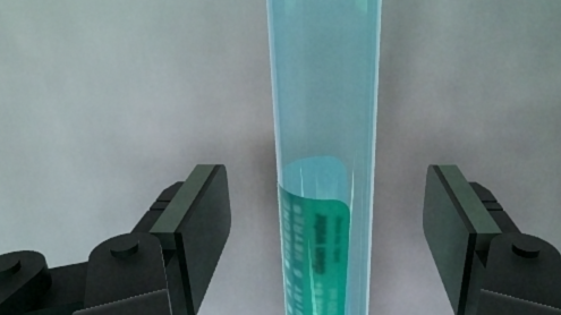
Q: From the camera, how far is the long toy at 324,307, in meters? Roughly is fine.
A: Somewhere near 0.13 m.
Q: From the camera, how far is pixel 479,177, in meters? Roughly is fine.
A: Somewhere near 0.14 m.
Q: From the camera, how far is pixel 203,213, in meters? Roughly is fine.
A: Somewhere near 0.10 m.
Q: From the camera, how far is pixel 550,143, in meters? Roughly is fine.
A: Somewhere near 0.14 m.
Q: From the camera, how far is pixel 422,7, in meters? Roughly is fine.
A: Somewhere near 0.13 m.
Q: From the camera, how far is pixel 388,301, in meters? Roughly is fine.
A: Somewhere near 0.17 m.
